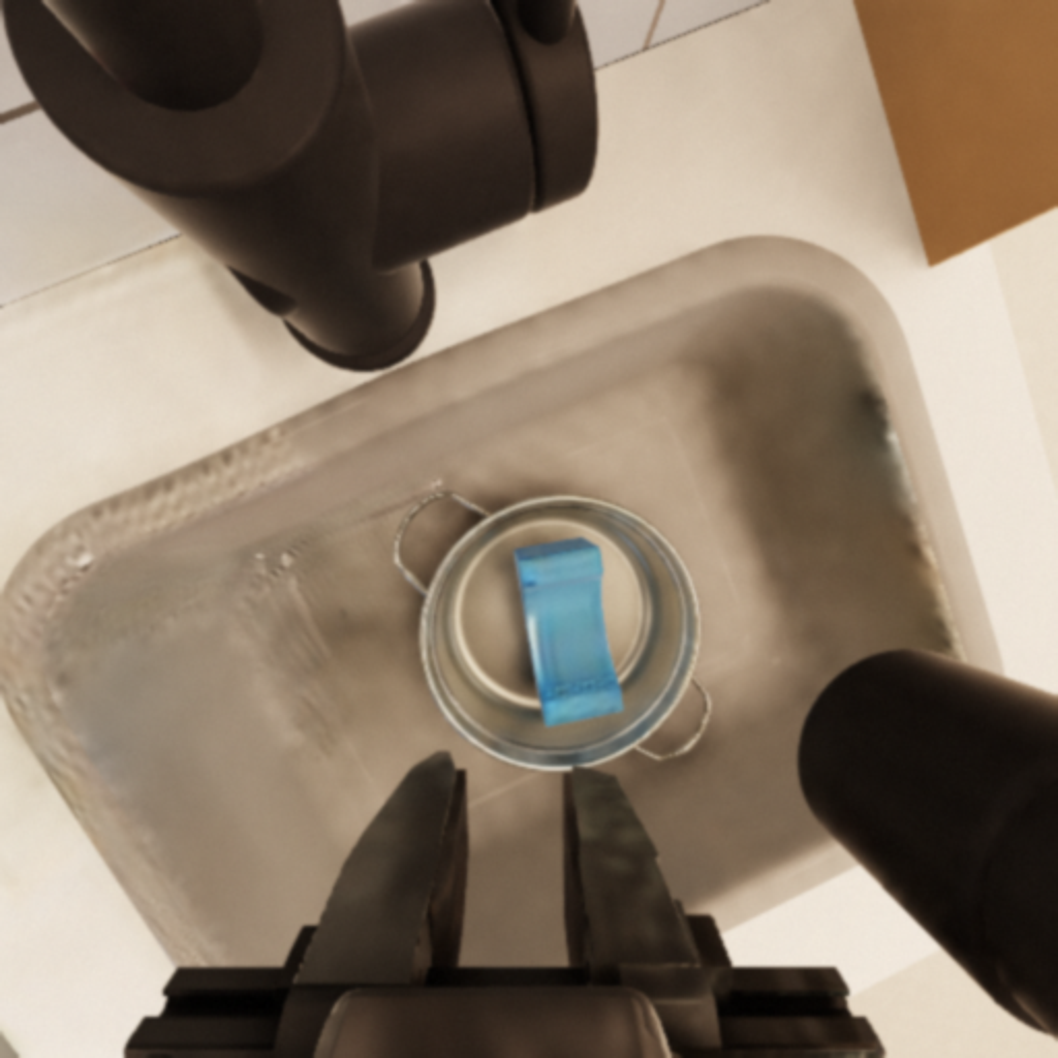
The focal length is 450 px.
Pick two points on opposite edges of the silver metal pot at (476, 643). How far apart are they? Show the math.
Actual span ≈ 10.0 cm
Edge pixels: (419, 640), (700, 609)
Span in pixels = √((700 - 419)² + (640 - 609)²) = 283 px
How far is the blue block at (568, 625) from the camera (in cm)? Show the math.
Actual span ≈ 6.5 cm
Edge pixels: (555, 541), (584, 718)
Span in pixels = √((584 - 555)² + (718 - 541)²) = 179 px
Distance = focal length × actual span / span in pixels = 450 × 6.5 / 179 = 16.3 cm
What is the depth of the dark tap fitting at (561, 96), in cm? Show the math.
Actual span ≈ 1.1 cm
Edge pixels: (525, 104), (596, 90)
Span in pixels = √((596 - 525)² + (104 - 90)²) = 72 px
Distance = focal length × actual span / span in pixels = 450 × 1.1 / 72 = 6.9 cm
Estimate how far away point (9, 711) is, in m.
0.106
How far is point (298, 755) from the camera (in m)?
0.171
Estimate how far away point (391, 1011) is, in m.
0.038
